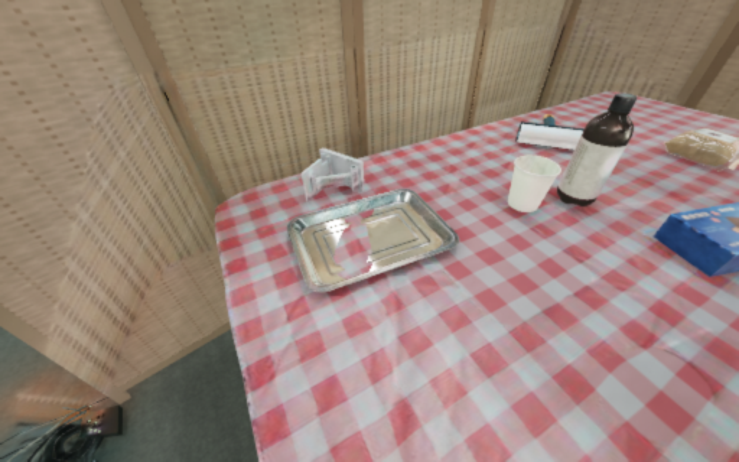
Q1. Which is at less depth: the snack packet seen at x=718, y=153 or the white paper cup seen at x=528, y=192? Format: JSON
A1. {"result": "white paper cup"}

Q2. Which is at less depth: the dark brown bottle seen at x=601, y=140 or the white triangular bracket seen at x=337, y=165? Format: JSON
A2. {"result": "dark brown bottle"}

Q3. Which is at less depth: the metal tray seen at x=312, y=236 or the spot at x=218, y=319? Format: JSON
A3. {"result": "metal tray seen at x=312, y=236"}

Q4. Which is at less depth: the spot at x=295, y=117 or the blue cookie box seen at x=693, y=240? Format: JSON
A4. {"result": "blue cookie box seen at x=693, y=240"}

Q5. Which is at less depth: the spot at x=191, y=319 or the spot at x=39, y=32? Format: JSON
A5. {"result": "spot at x=39, y=32"}

